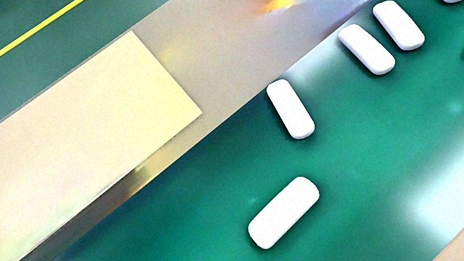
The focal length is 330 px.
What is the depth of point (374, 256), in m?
0.359
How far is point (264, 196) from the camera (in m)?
0.427
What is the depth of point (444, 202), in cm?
36.9
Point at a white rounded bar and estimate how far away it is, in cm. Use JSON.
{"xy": [290, 106], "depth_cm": 46.4}
